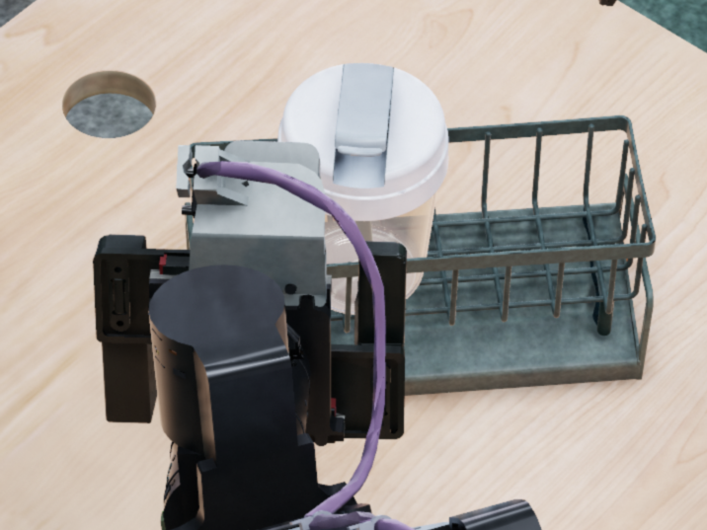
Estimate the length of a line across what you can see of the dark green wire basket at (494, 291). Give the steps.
True size ≈ 13.6 cm
Edges: (517, 123), (535, 385)
Size in pixels = √((535 − 517)² + (385 − 123)²) = 263 px
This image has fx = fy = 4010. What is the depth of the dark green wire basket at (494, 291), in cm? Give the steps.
Depth = focal length × true size ÷ size in pixels = 4010 × 13.6 ÷ 263 = 207.4 cm
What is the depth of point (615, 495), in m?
2.024
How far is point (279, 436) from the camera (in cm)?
165.9
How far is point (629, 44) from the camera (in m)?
2.236
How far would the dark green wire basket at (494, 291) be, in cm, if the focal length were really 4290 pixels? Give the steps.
Depth = focal length × true size ÷ size in pixels = 4290 × 13.6 ÷ 263 = 221.8 cm
